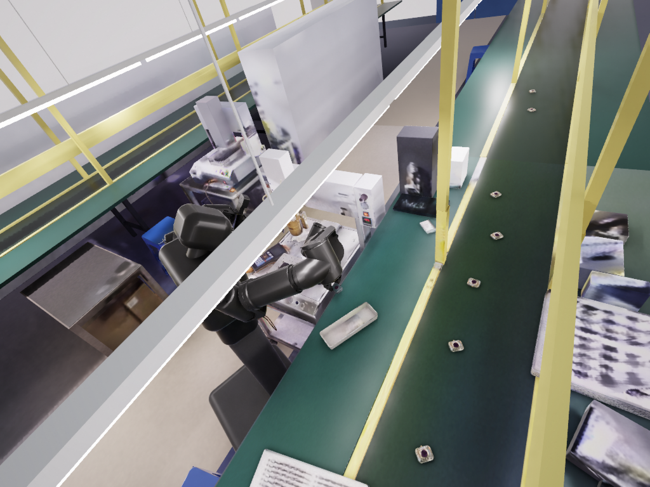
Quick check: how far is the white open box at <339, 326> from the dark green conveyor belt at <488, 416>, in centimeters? I get 57.4 cm.
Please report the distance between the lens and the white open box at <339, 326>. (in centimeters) Depth: 130.2 cm.
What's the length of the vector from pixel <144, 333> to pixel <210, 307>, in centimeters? It's about 10.1 cm.
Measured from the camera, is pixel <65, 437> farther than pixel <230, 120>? no
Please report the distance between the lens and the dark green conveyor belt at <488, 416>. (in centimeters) The dark green conveyor belt at <488, 416> sits about 97.7 cm away.
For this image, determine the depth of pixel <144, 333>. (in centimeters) I'd estimate 49.4 cm.
